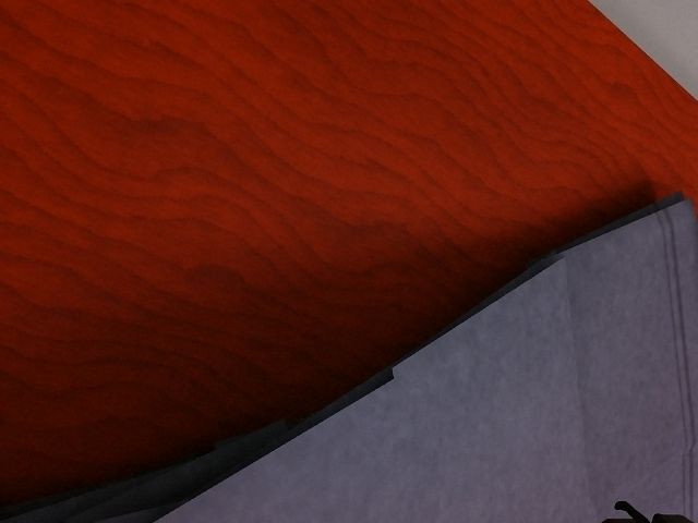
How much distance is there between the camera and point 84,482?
0.556 ft

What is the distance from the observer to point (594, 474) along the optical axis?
0.785 feet

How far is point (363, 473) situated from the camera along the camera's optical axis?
0.163 meters

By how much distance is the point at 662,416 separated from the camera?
254 mm

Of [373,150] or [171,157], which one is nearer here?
[171,157]

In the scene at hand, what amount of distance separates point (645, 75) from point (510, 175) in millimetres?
68

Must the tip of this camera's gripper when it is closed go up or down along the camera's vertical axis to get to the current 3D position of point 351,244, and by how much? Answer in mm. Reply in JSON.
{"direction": "up", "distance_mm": 51}

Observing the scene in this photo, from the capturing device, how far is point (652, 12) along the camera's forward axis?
36.2cm

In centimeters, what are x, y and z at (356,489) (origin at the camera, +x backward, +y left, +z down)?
(-16.2, -0.2, 5.0)

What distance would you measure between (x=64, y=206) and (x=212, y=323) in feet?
0.145

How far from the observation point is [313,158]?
7.50 inches

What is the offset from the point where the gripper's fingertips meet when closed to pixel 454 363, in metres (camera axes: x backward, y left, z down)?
(-0.071, 0.018, -0.021)

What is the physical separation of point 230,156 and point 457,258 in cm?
7.6

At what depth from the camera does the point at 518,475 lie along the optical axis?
0.682 feet

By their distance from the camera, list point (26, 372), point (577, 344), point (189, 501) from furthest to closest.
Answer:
1. point (577, 344)
2. point (26, 372)
3. point (189, 501)

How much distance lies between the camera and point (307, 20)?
7.30 inches

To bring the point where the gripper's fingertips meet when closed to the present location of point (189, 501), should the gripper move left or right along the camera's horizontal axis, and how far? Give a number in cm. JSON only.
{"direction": "left", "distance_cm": 7.4}

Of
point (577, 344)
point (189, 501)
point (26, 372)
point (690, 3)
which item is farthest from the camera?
point (690, 3)

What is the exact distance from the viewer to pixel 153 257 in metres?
0.172

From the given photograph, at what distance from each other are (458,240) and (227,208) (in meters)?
0.073

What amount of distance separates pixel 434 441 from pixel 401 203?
66 millimetres

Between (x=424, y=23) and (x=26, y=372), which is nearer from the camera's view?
(x=26, y=372)

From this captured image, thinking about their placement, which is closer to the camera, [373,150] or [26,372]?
[26,372]

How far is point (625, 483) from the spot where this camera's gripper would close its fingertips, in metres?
0.147

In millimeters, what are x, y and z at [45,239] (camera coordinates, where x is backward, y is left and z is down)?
(-160, 66, -5)

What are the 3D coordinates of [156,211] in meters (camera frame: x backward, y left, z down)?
(-0.171, 0.045, -0.012)

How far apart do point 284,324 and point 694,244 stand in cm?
15.0
